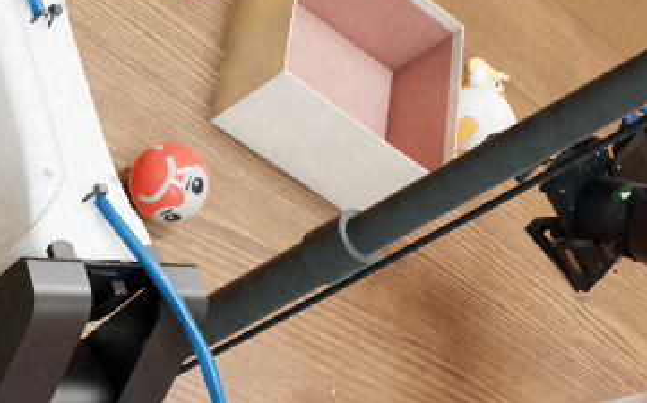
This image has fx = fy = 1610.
Of the surface at (396, 323) and the red ball at pixel (167, 167), which has the smaller depth?
The red ball at pixel (167, 167).

Of the surface at (341, 33) and the surface at (570, 196), which has the smaller depth?
The surface at (570, 196).

Of the surface at (619, 371) and the surface at (140, 393), which has the smaller depth?
The surface at (140, 393).

Find the distance between the open box container at pixel (319, 90) and the camera. Answer in meters.
1.40 meters.

What's the depth of the surface at (336, 33) in this frame, in meters?
1.46 meters.

Depth reading at the surface at (393, 2), in meters?
1.42 meters.

